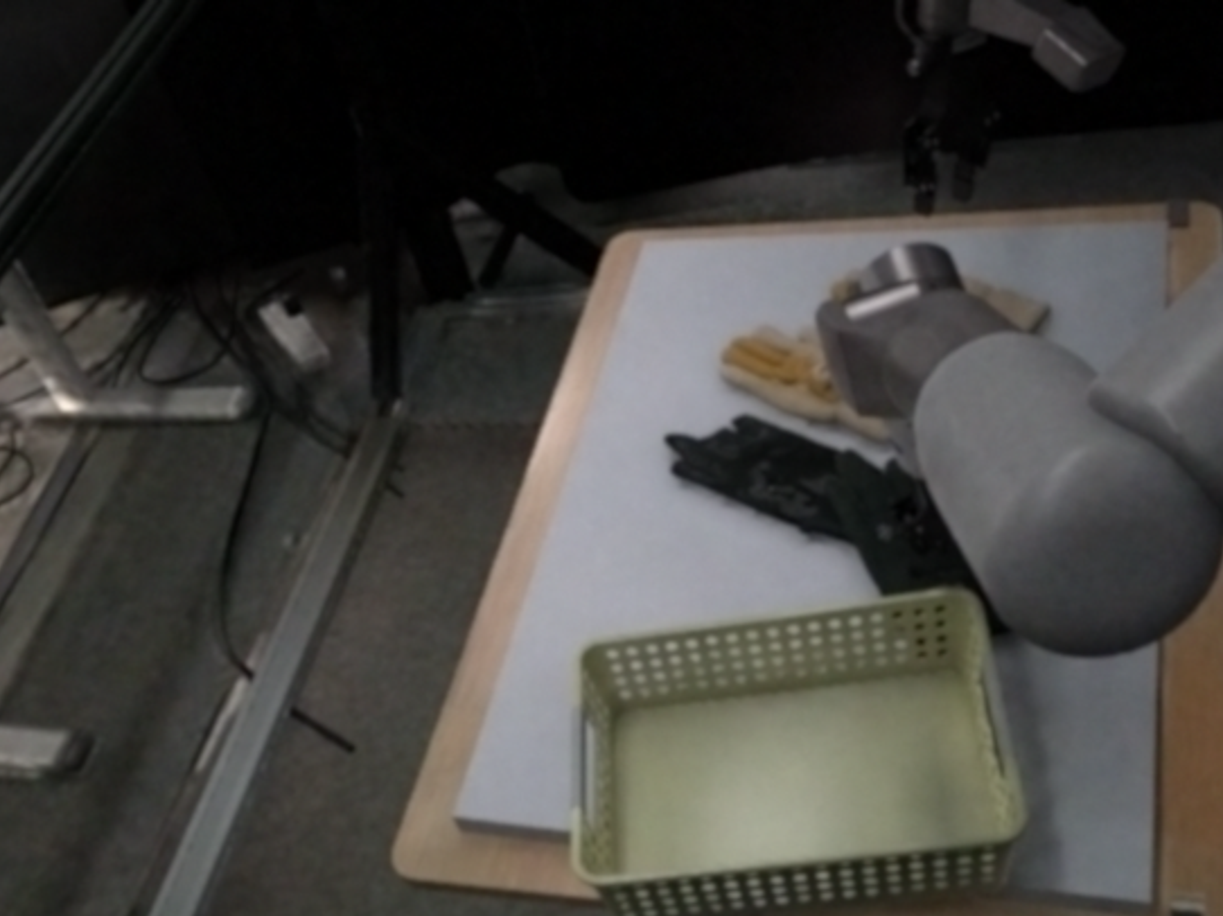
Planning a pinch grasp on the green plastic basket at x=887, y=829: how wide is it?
29.2 cm
